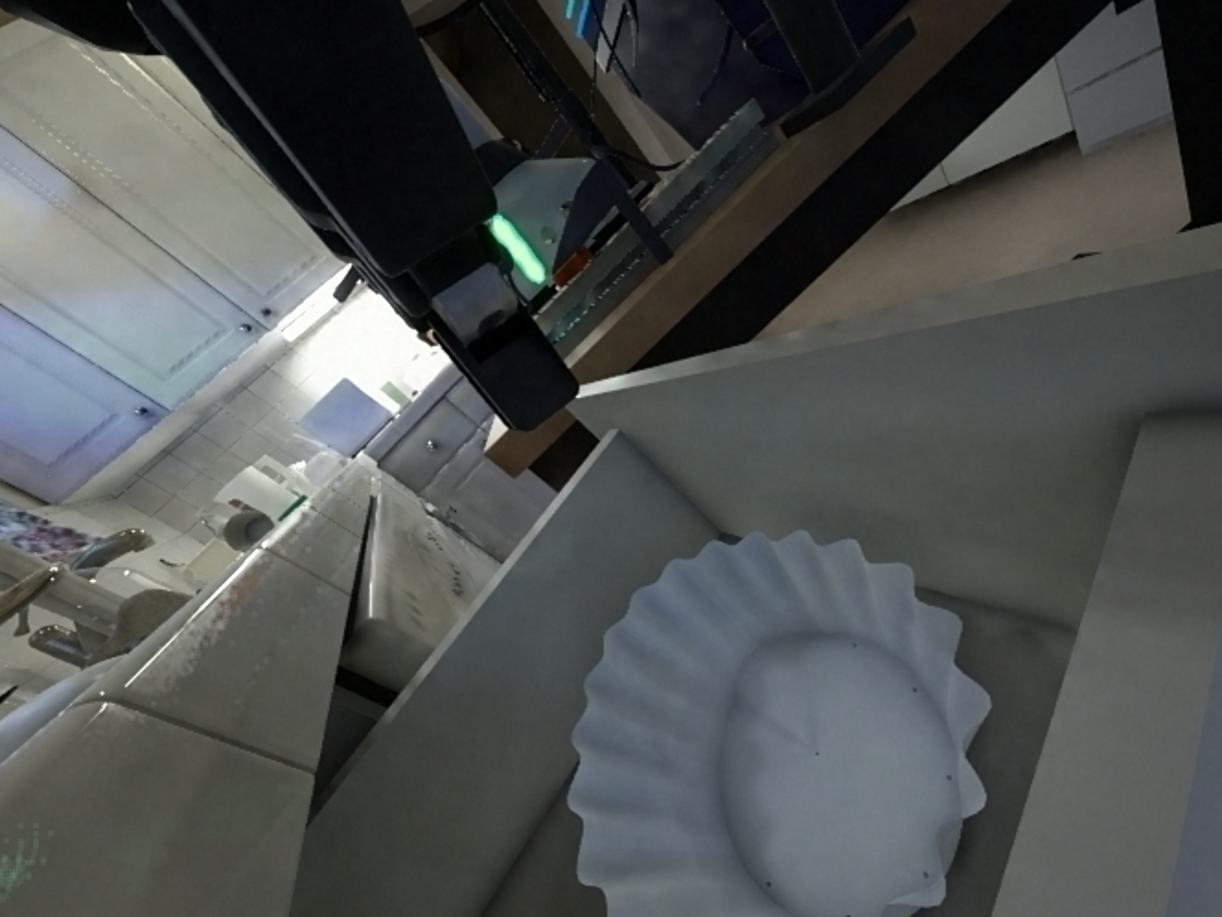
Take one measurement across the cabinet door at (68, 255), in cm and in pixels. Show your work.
Actual span ~ 39.0 cm
Edge pixels: (22, 316), (106, 206)
Apparent span = sqrt((106 - 22)**2 + (316 - 206)**2) = 138 px
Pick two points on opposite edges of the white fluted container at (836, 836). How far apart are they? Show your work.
Actual span ~ 11.5 cm
Edge pixels: (579, 764), (984, 790)
Apparent span = sqrt((984 - 579)**2 + (790 - 764)**2) = 406 px
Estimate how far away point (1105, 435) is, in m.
0.084
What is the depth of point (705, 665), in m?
0.196
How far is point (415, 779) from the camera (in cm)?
19.8
